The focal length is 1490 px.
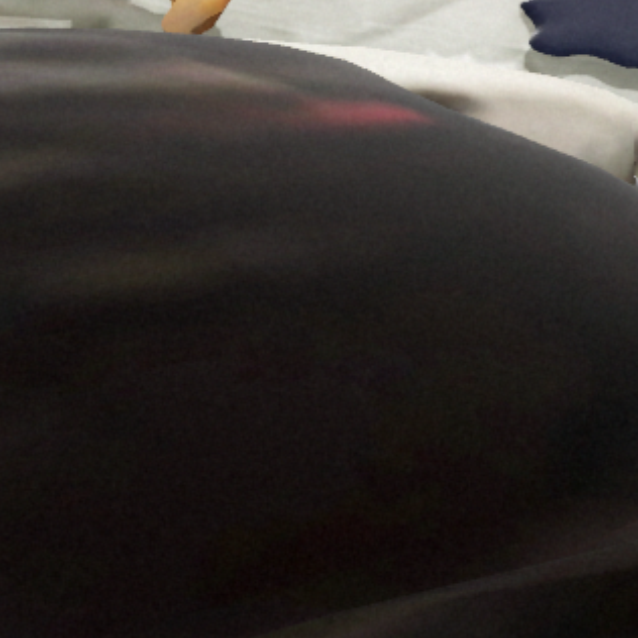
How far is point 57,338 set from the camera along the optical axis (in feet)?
1.381

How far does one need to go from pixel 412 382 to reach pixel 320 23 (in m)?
0.511

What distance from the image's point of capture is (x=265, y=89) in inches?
21.72

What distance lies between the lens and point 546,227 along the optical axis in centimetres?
48.1

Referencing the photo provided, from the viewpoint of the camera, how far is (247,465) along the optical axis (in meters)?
0.386

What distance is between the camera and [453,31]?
891 millimetres

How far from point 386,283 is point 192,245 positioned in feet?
0.199

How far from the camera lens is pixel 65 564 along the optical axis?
36.4 centimetres

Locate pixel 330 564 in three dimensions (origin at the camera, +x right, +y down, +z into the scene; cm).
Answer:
(0.3, 6.1, 36.9)

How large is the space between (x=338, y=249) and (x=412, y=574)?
0.399 ft

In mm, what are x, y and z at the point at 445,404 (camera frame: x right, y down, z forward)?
(34, 23, 408)

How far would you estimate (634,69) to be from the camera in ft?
2.887

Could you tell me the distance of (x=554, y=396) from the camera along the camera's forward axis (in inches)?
16.44

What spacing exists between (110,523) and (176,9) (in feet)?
1.654

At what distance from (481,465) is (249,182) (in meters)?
0.138

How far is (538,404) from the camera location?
1.359ft

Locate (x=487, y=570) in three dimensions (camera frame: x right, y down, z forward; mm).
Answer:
(41, 62, 373)
